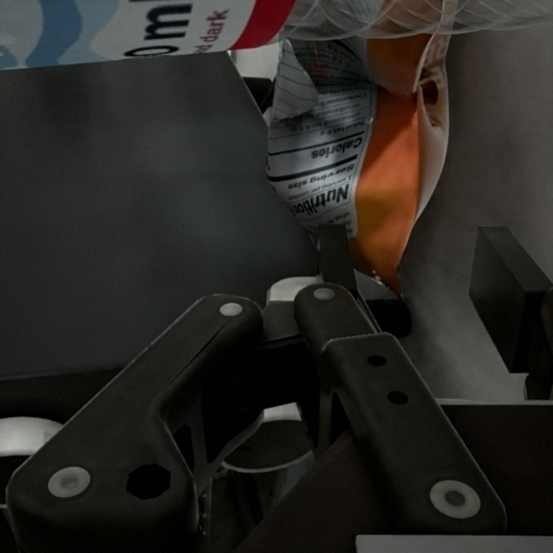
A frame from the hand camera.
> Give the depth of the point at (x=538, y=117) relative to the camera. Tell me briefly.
I'd estimate 169 millimetres.
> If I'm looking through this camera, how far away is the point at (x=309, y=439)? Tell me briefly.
It's 123 millimetres away.
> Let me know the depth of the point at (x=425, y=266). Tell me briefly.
240 millimetres or so.
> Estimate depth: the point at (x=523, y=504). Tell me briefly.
It's roughly 79 millimetres from the lens.
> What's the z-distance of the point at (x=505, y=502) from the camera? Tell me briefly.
Maybe 79 millimetres.
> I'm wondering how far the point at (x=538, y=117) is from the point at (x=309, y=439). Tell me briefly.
Approximately 109 millimetres.
